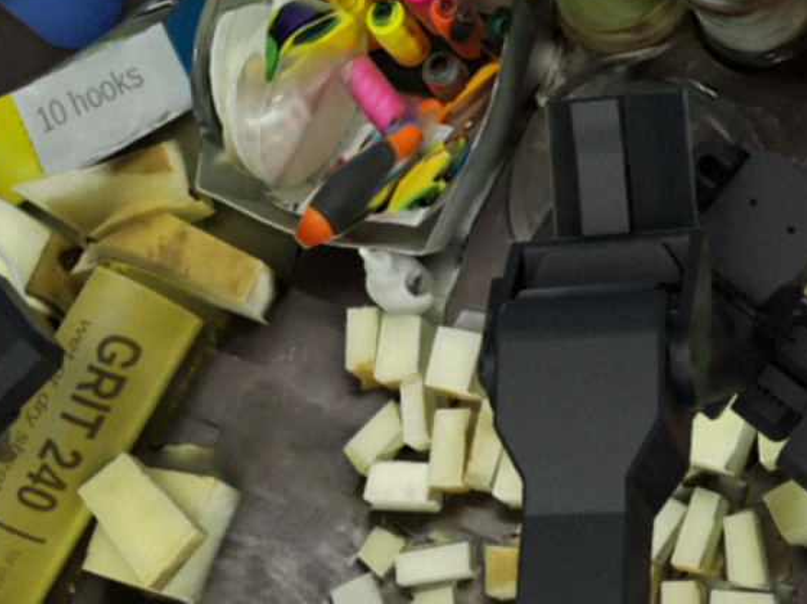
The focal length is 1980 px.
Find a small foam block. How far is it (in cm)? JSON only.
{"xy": [407, 477], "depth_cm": 103.9}
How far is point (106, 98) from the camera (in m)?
1.18
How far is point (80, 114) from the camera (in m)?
1.18
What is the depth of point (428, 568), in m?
1.03
